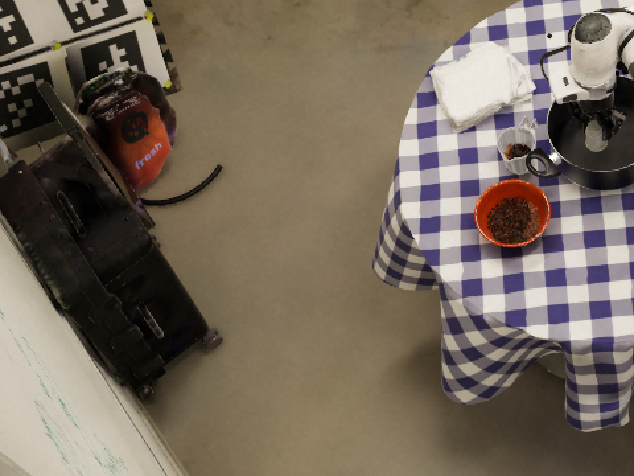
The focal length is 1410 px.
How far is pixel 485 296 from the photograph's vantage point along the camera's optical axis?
3001 mm

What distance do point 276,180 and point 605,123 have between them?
142.2 cm

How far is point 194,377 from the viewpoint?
389.2cm

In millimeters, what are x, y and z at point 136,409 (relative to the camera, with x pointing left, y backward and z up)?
(480, -3773, -455)

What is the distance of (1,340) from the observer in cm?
223.9

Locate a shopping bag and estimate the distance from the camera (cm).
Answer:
(107, 113), 390.8 cm

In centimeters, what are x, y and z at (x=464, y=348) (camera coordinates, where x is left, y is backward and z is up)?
(-32.5, -310.8, -24.3)

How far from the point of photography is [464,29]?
4.215 metres

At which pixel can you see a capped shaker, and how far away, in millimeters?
[596, 139], 2940 millimeters

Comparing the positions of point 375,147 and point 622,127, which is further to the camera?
point 375,147

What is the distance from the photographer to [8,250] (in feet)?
10.762

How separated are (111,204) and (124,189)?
1.818 ft

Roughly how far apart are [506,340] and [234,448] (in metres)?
1.016

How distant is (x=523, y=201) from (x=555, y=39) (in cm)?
43.6

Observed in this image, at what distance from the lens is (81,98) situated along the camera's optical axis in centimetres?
391.8

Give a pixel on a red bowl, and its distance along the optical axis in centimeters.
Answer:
(484, 205), 305.8 centimeters

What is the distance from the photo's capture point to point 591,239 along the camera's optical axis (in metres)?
3.007

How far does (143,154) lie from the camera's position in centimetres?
407.2

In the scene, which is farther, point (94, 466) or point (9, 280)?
point (9, 280)

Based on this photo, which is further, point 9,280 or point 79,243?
point 79,243

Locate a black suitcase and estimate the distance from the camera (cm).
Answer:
(149, 300), 358.0 cm
